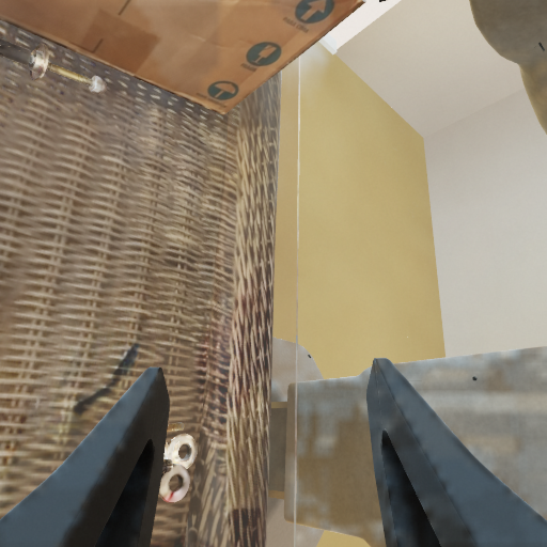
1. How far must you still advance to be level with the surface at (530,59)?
34.8 cm
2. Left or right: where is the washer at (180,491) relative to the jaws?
Left
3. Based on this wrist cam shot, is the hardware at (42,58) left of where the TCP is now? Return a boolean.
True
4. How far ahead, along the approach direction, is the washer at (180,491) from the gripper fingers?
7.5 cm
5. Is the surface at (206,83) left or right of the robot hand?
Left
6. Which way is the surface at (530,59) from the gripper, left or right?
Right
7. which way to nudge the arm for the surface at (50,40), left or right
Left
